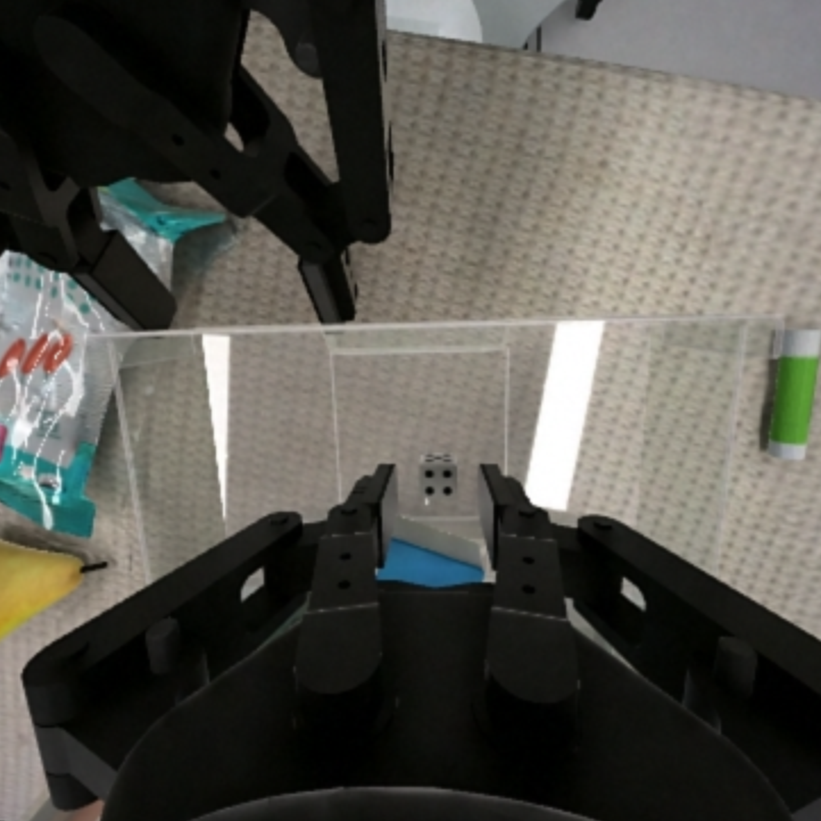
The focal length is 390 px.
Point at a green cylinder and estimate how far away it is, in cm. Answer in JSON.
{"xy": [794, 410], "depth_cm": 21.3}
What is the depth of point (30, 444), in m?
0.23
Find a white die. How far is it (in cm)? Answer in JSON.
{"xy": [430, 474], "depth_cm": 16.2}
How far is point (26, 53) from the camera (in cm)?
7.8
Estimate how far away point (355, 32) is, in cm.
7.3
